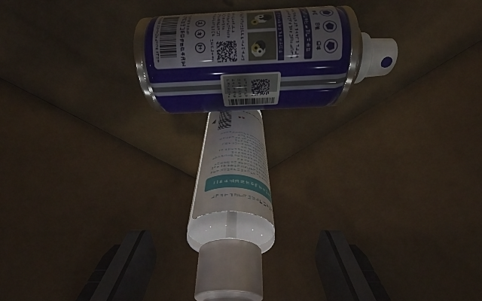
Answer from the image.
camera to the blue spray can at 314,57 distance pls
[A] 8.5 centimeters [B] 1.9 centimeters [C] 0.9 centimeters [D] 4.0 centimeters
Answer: [A] 8.5 centimeters
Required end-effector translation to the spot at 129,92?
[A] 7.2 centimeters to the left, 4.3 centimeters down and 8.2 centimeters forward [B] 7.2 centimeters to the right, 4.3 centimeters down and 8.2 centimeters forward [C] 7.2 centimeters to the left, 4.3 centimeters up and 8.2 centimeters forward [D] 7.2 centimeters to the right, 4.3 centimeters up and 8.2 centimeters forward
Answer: [C] 7.2 centimeters to the left, 4.3 centimeters up and 8.2 centimeters forward
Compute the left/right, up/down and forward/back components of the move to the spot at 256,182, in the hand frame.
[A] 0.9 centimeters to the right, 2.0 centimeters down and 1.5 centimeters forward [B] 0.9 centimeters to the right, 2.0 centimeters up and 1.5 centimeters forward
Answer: [B] 0.9 centimeters to the right, 2.0 centimeters up and 1.5 centimeters forward
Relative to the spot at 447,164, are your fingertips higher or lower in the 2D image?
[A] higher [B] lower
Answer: [B] lower
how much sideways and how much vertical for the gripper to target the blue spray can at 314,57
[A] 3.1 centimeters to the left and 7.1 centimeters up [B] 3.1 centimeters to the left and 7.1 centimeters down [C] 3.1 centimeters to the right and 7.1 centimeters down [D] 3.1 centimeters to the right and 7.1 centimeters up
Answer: [D] 3.1 centimeters to the right and 7.1 centimeters up
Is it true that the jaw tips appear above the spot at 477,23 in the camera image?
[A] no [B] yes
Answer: [A] no
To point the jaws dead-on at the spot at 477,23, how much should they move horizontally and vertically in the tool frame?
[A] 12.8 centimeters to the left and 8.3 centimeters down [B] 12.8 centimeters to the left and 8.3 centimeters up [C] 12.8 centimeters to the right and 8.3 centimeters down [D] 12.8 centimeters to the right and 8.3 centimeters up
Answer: [D] 12.8 centimeters to the right and 8.3 centimeters up
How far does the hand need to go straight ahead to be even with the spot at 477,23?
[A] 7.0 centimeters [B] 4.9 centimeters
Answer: [A] 7.0 centimeters
